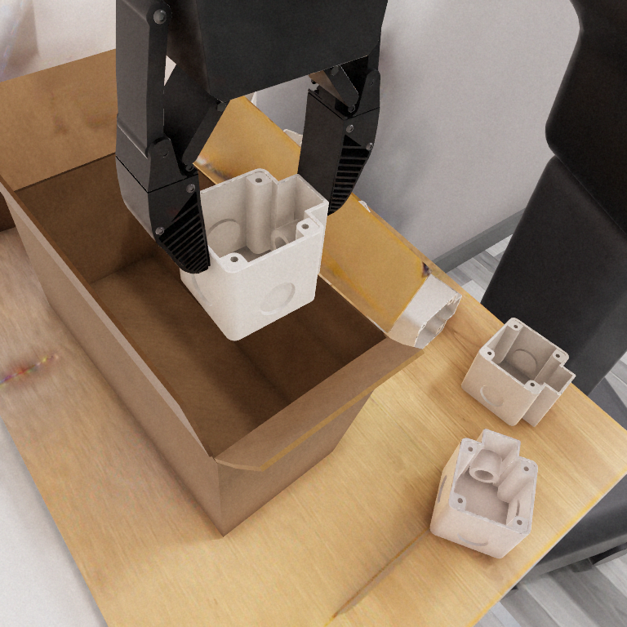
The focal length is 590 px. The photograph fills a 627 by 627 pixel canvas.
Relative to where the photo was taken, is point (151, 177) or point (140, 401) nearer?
point (151, 177)

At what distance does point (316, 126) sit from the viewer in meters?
0.28

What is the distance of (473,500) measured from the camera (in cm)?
45.2

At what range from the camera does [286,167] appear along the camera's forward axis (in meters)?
0.44

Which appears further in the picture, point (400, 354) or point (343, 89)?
point (400, 354)

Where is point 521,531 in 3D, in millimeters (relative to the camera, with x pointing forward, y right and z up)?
(388, 137, -143)

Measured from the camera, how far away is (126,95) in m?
0.21

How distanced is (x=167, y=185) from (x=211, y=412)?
28.4cm

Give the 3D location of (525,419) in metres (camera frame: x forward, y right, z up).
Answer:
(0.501, 0.180, -0.090)

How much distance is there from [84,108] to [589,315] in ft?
1.88

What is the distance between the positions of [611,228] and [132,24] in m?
0.57

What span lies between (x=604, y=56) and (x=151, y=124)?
20.54 inches

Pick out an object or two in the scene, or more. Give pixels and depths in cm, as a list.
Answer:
- white junction box (258,235): 33.0 cm

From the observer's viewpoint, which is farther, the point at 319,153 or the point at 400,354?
the point at 400,354

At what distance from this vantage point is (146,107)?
0.20 metres

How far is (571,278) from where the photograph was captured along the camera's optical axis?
693mm

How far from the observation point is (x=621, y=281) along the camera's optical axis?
0.64 meters

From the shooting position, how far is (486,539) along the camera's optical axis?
0.41 meters
